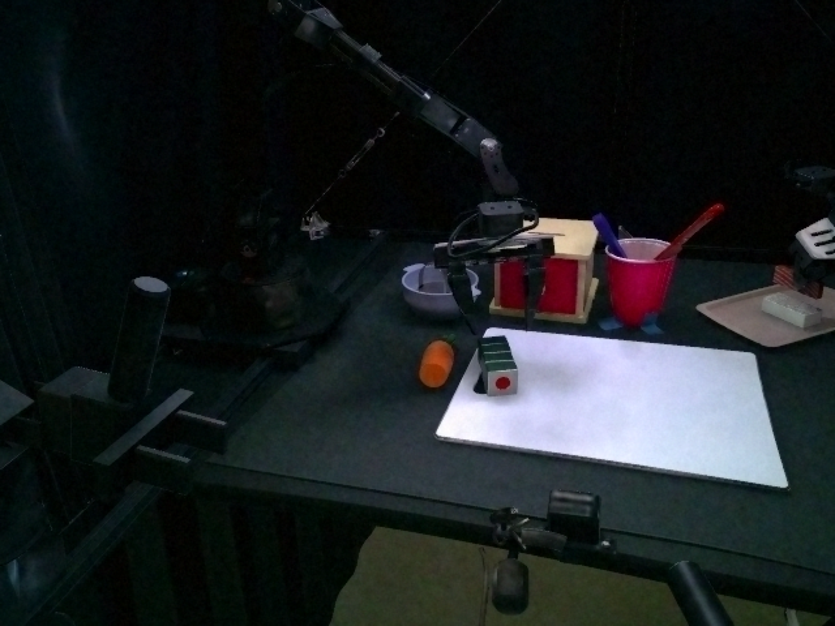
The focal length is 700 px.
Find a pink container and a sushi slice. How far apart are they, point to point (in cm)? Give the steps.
Pink container: at (636, 281), depth ≈ 96.7 cm
Sushi slice: at (495, 374), depth ≈ 84.2 cm
Gap in the image plane ≈ 24.1 cm
Depth gap = 96.7 − 84.2 = 12.5 cm
Straight-line distance = √(gap in the image plane² + depth gap²) = √(24.1² + 12.5²) = 27.1 cm
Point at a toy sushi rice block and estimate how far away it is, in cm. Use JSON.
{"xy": [789, 312], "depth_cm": 99.1}
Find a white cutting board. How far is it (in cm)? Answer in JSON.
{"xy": [572, 380], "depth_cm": 88.3}
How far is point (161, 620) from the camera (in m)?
0.896
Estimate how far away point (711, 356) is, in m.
0.920
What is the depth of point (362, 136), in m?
1.334
